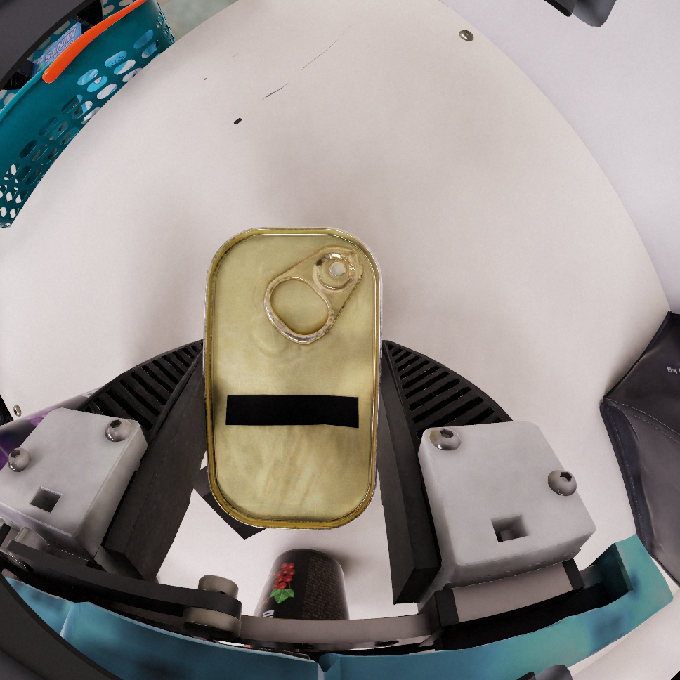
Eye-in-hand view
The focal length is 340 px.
> Please say if the teal basket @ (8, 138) is on the left or right of the tool.
(A) left
(B) right
(A) left
> Estimate the vertical offset, in the gripper's frame, from the end-effector axis to the teal basket.
(A) down: 15.4cm
(B) up: 15.4cm
(B) up: 15.4cm
